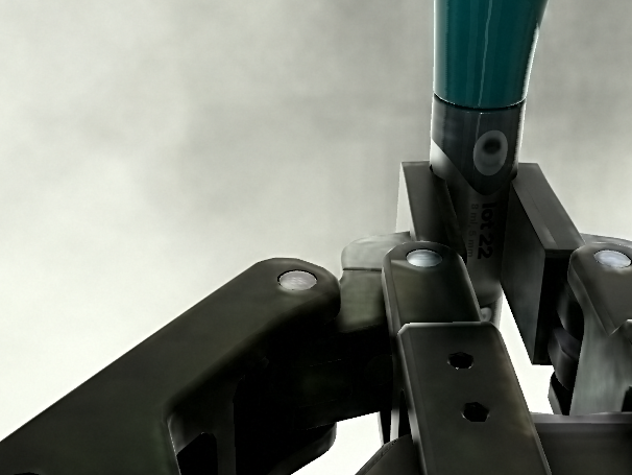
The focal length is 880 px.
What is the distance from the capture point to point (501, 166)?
0.153 m

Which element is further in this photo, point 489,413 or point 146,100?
point 146,100

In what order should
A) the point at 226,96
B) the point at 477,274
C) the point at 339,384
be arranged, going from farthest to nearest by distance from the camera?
the point at 226,96, the point at 477,274, the point at 339,384

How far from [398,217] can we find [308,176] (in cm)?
5.1

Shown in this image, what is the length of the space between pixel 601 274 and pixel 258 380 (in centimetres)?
5.2

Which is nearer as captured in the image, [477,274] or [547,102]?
[477,274]

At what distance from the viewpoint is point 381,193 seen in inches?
8.49

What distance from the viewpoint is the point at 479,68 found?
14.3 cm

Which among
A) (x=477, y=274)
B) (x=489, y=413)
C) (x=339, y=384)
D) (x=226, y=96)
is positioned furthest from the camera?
(x=226, y=96)

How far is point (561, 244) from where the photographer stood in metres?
0.135

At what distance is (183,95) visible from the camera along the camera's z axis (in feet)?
0.666

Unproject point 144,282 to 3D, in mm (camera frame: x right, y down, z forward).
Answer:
(-44, 11, 228)

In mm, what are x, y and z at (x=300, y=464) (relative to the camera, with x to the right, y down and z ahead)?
(-2, 32, 125)

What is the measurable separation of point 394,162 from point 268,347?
108 millimetres

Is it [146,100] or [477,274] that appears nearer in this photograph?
[477,274]

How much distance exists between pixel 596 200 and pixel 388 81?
0.202 ft

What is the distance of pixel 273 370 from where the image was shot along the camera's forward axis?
0.409 feet

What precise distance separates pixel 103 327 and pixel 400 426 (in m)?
0.145

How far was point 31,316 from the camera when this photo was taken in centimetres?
23.3

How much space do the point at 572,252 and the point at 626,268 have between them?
0.038 ft

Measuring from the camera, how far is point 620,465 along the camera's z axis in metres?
0.091

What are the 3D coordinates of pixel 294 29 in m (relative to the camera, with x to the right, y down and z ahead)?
(-0.005, -0.047, 0.195)

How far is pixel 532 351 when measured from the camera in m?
0.143
